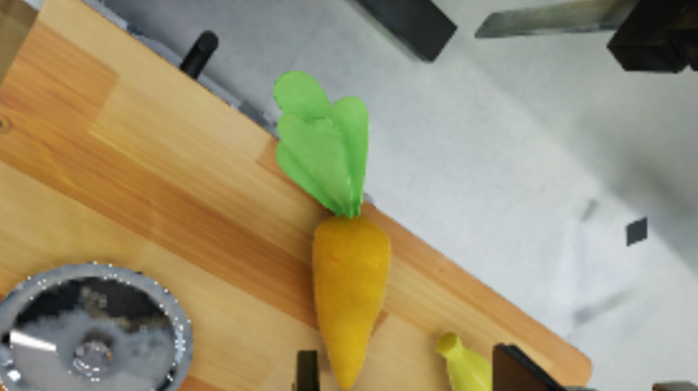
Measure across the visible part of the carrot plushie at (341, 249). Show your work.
Real size ≈ 15.4 cm
Edges: (311, 76), (362, 365)
Size in pixels = √((362 - 311)² + (365 - 76)²) = 293 px
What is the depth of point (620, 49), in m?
0.19
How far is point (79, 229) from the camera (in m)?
0.23
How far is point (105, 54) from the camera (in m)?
0.20
